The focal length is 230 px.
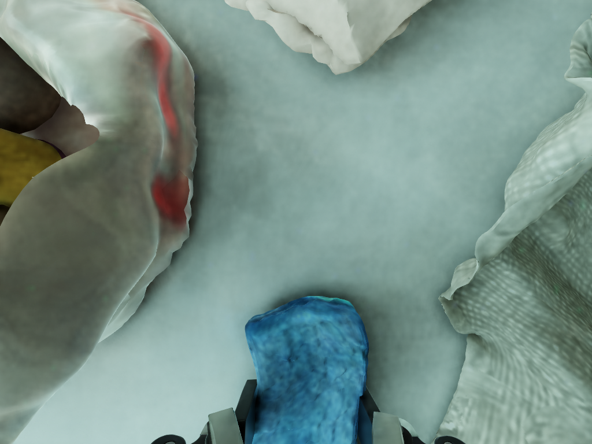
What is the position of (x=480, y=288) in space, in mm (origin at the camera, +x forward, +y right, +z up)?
(147, 116, -42)

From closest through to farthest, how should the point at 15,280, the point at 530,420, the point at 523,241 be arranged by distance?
the point at 15,280
the point at 530,420
the point at 523,241

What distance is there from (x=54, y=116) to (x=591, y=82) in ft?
0.94

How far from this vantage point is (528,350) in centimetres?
12.6

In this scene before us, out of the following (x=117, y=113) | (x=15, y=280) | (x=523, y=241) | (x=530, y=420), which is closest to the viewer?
(x=15, y=280)

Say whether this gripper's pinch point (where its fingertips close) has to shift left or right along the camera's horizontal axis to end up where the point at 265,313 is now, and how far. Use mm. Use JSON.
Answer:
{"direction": "left", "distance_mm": 23}

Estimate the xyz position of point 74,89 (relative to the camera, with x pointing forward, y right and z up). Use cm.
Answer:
(9.2, -8.7, 5.2)

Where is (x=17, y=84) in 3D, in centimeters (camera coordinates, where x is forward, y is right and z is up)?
(13.0, -15.6, 7.7)

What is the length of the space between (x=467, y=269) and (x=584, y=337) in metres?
0.07

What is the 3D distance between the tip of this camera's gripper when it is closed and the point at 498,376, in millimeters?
112

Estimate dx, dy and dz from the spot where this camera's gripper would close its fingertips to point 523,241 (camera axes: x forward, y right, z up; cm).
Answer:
(0.4, 13.6, 9.0)

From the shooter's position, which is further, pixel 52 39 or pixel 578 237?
pixel 578 237

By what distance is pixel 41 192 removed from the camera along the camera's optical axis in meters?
0.07

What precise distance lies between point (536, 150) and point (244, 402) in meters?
0.19

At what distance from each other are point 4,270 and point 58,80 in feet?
0.27

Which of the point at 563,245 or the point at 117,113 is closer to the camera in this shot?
the point at 117,113

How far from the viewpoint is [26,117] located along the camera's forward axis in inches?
5.42

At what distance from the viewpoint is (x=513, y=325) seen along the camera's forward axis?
132 millimetres

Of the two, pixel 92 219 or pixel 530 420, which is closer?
pixel 92 219

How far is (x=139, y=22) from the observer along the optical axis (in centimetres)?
12.0

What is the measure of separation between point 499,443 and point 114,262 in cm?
20.7

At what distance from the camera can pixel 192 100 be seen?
0.16m

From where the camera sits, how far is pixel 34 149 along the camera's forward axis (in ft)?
0.45

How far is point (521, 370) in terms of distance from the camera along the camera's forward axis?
0.13 metres

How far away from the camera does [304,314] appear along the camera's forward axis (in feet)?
0.41

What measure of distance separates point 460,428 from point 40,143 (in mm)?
304
